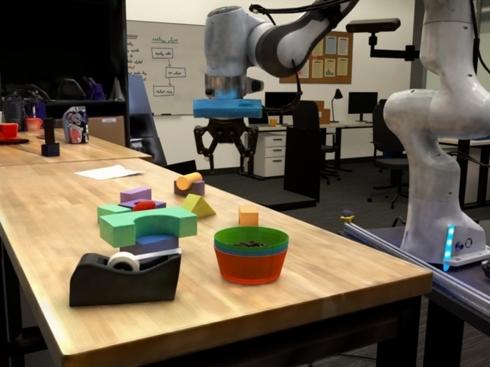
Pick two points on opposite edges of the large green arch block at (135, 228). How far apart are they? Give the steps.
True size ≈ 16.6 cm
Edges: (99, 233), (197, 220)
Apparent size = √((197 - 99)² + (233 - 220)²) = 99 px
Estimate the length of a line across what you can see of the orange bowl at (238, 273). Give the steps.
True size ≈ 10.0 cm
Edges: (218, 263), (282, 265)
Apparent size = √((282 - 218)² + (265 - 263)²) = 64 px
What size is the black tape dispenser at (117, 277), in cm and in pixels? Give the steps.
True size ≈ 14.6 cm
Edges: (70, 280), (179, 274)
Apparent size = √((179 - 70)² + (280 - 274)²) = 109 px
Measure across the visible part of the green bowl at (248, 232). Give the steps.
True size ≈ 11.9 cm
Edges: (214, 239), (289, 239)
Apparent size = 289 - 214 = 75 px
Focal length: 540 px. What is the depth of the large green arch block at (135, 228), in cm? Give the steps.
Distance = focal length · true size / apparent size = 540 · 16.6 / 99 = 90.5 cm
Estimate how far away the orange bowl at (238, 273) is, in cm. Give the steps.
Distance = focal length · true size / apparent size = 540 · 10.0 / 64 = 84.4 cm
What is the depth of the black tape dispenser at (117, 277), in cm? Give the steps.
Distance = focal length · true size / apparent size = 540 · 14.6 / 109 = 72.3 cm
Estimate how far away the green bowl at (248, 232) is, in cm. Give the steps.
Distance = focal length · true size / apparent size = 540 · 11.9 / 75 = 85.7 cm
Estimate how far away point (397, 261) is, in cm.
94.2
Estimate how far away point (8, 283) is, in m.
2.01
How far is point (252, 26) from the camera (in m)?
1.10
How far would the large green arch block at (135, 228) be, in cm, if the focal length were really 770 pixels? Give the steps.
Distance = focal length · true size / apparent size = 770 · 16.6 / 99 = 129.1 cm
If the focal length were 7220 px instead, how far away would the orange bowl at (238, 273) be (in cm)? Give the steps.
Distance = focal length · true size / apparent size = 7220 · 10.0 / 64 = 1128.1 cm
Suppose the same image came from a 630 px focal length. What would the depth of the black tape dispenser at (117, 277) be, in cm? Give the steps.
Distance = focal length · true size / apparent size = 630 · 14.6 / 109 = 84.4 cm
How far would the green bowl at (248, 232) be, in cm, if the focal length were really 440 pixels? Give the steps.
Distance = focal length · true size / apparent size = 440 · 11.9 / 75 = 69.8 cm
